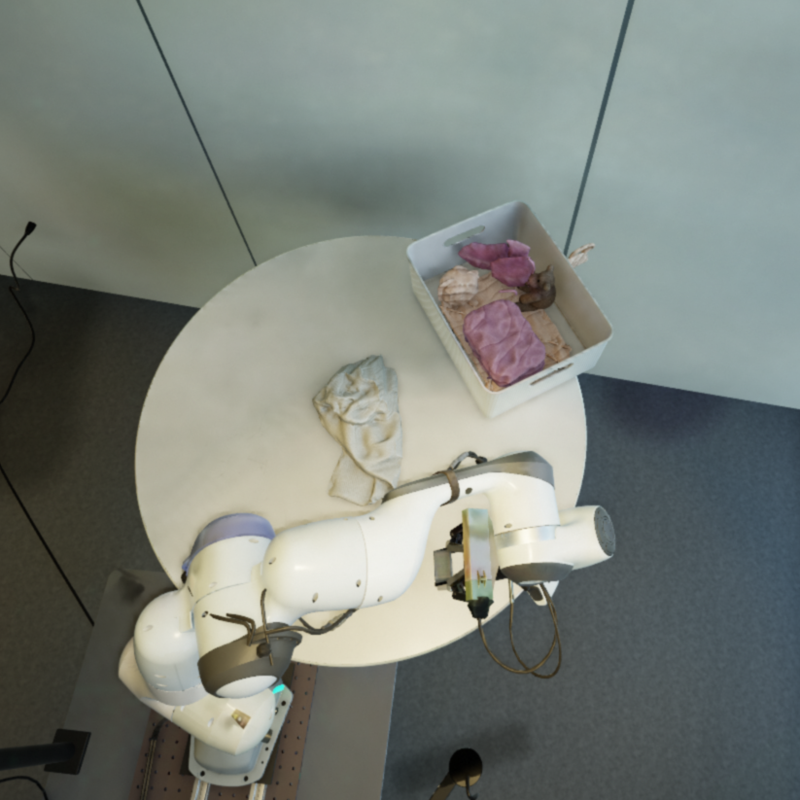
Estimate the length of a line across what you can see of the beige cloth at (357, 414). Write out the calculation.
Physical size ≈ 30.0 cm
Opposite edges: (350, 363), (372, 504)
Size in the image = sqrt((372 - 350)^2 + (504 - 363)^2) = 143 px
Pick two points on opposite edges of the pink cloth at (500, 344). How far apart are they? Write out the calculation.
Physical size ≈ 13.1 cm
Opposite edges: (477, 358), (531, 326)
Size in the image = sqrt((531 - 477)^2 + (358 - 326)^2) = 63 px
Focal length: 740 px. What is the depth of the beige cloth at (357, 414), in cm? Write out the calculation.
Distance from the camera = focal length * physical size / size in the image = 740 * 30.0 / 143 = 155.2 cm
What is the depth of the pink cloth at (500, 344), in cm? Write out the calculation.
Distance from the camera = focal length * physical size / size in the image = 740 * 13.1 / 63 = 153.9 cm
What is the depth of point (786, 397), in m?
2.667
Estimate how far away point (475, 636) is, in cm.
234.3
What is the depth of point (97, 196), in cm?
223.8
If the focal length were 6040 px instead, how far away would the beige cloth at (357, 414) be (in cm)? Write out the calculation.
Distance from the camera = focal length * physical size / size in the image = 6040 * 30.0 / 143 = 1267.1 cm
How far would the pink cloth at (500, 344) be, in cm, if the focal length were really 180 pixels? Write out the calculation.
Distance from the camera = focal length * physical size / size in the image = 180 * 13.1 / 63 = 37.4 cm
